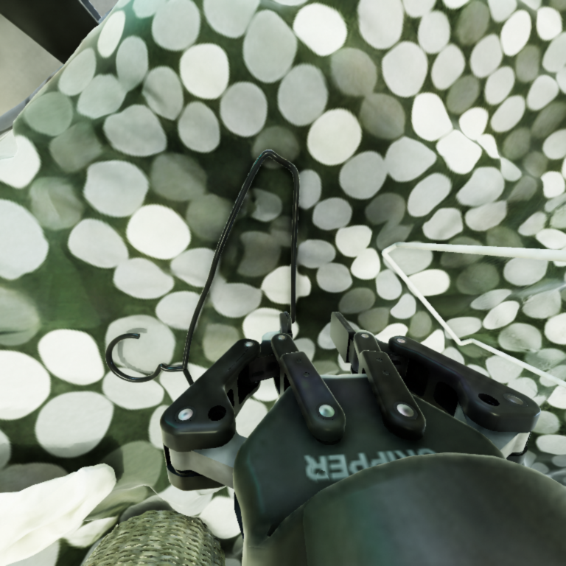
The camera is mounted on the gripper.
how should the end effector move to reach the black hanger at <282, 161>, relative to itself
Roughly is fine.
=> left 2 centimeters; up 14 centimeters; forward 7 centimeters
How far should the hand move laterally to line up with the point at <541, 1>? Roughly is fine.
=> right 22 centimeters
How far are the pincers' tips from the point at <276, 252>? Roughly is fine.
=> approximately 9 centimeters
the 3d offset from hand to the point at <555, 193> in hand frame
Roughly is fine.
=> right 28 centimeters; up 11 centimeters; forward 7 centimeters
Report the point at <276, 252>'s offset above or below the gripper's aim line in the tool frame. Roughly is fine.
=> up 5 centimeters
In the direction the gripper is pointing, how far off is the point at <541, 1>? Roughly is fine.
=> approximately 8 centimeters
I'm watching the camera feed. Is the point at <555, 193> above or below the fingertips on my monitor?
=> above
